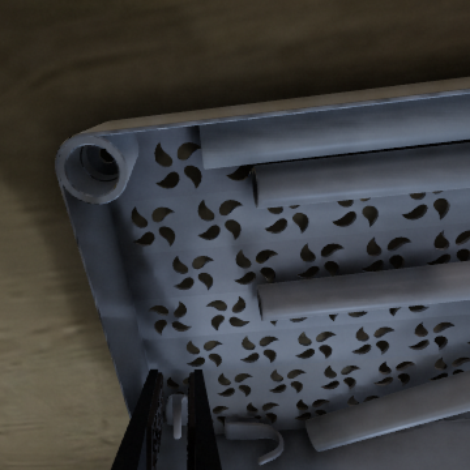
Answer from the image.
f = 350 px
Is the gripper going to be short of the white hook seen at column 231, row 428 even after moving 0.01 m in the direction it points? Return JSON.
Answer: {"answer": true}
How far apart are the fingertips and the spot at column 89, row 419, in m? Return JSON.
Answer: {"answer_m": 0.080}
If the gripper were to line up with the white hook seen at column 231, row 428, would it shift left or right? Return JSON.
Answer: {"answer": "right"}
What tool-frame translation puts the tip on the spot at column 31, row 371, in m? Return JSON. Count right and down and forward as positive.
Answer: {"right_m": -0.084, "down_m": 0.000, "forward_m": 0.026}
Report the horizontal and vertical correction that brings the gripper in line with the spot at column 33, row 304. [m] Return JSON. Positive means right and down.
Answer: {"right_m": -0.073, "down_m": -0.044}
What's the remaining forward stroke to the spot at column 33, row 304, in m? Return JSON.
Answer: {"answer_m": 0.007}
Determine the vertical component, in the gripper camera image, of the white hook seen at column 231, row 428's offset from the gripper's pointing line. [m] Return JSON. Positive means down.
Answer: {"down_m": 0.035}
